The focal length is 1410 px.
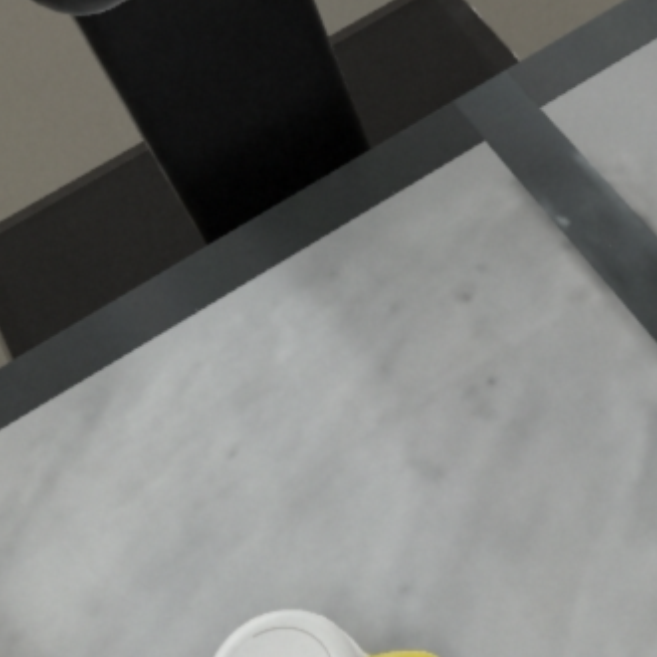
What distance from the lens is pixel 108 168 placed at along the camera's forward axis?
141.9 centimetres

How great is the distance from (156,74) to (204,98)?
0.045 metres

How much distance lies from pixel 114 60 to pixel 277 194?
200 millimetres

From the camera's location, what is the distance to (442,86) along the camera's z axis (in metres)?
1.357

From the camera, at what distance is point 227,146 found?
1015mm

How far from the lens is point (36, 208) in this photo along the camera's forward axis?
55.76 inches

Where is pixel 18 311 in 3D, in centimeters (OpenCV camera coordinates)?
(-28.9, -1.7, 134.7)

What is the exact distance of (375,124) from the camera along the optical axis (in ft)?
4.441

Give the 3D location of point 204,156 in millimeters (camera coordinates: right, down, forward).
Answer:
(-89, -123, 1012)

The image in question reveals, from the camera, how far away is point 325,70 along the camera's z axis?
1.005m

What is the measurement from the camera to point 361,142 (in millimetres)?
1079

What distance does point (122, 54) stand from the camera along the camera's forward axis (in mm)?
914

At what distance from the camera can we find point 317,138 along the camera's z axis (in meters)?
1.051

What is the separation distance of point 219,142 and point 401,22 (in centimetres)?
46.9

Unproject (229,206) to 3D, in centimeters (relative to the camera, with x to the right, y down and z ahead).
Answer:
(-7.4, -9.2, 106.1)
